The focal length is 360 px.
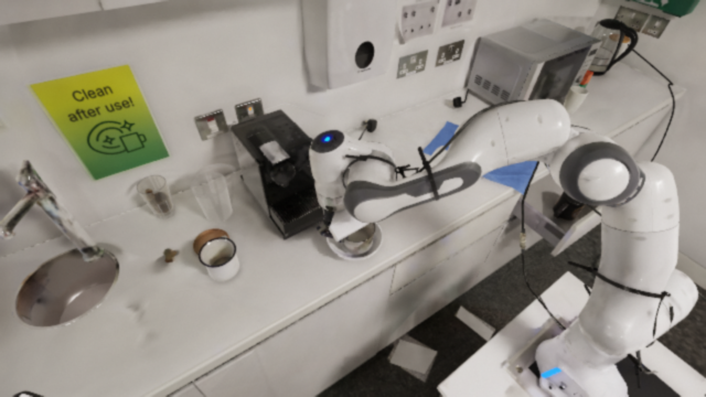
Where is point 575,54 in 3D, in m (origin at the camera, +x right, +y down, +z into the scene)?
(0.901, -0.583, 1.441)

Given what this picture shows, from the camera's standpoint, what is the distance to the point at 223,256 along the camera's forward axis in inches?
39.06

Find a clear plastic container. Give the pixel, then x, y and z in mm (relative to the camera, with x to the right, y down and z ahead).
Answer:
(215, 199), at (-389, 2, 1007)

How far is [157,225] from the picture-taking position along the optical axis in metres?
1.069

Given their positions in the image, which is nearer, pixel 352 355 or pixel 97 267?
pixel 97 267

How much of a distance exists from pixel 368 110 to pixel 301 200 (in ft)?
1.835

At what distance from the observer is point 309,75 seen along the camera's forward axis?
3.768 feet

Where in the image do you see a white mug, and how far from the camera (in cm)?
(218, 254), 97.9 cm

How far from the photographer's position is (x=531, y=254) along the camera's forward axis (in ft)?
7.000

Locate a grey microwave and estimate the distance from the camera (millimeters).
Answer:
(556,63), 1401 millimeters

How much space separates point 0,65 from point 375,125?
1.069 metres

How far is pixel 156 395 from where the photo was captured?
0.762 m

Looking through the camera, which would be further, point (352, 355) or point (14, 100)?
point (352, 355)

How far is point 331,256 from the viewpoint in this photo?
1.011m

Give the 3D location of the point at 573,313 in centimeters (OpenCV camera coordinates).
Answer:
(66.3, 34.7, 107.1)

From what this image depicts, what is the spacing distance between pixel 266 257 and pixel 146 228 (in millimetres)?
384

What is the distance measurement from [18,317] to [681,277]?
1.470 meters

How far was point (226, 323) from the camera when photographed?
2.845 feet

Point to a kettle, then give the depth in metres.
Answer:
(607, 57), 1.754 metres

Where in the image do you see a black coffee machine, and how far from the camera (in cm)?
(271, 137), 98.7 cm

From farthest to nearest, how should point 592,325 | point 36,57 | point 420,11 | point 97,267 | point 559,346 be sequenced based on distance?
point 420,11, point 97,267, point 559,346, point 36,57, point 592,325

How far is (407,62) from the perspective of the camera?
1375 mm
